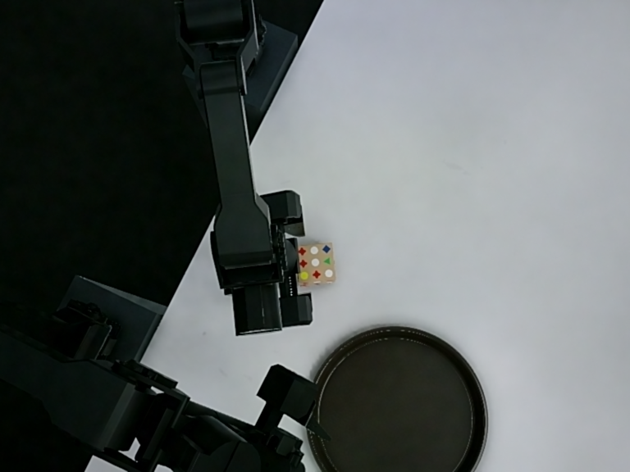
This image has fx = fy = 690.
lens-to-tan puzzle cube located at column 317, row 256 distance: 1034 mm
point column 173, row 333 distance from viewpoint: 1069 mm
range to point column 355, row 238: 1095 mm
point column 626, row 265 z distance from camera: 1088 mm
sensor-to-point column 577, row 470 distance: 1034 mm
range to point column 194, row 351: 1064 mm
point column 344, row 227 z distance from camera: 1098 mm
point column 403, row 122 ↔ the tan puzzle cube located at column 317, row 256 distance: 273 mm
